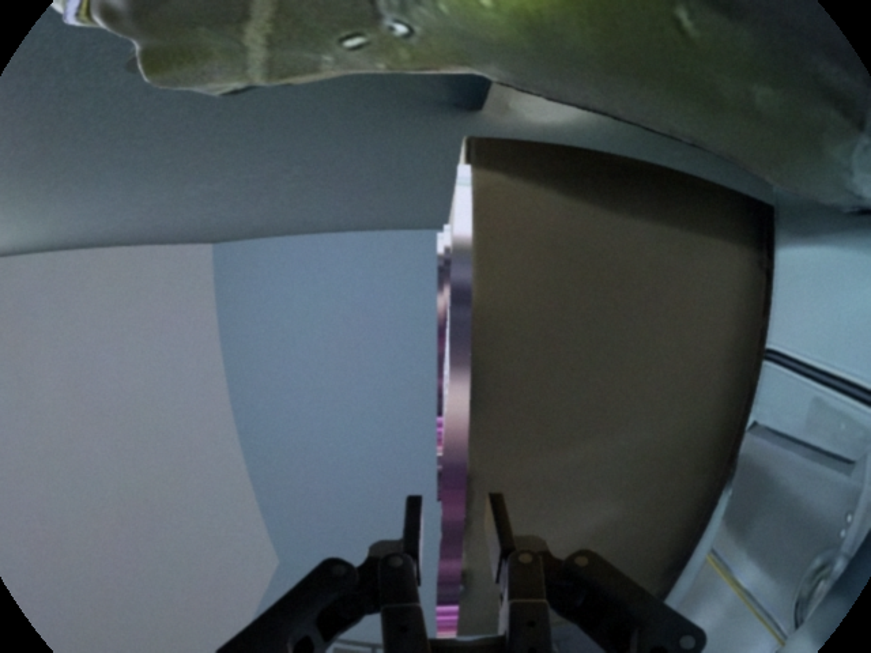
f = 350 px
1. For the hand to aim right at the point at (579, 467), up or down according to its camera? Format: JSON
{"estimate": "up"}
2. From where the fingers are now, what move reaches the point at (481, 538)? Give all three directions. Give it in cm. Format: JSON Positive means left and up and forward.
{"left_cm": -1.5, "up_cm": -3.0, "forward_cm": 1.0}
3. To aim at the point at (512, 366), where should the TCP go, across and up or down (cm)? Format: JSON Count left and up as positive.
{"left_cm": -2.2, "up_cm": 6.7}
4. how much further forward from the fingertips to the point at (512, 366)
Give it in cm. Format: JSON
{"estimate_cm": 0.6}
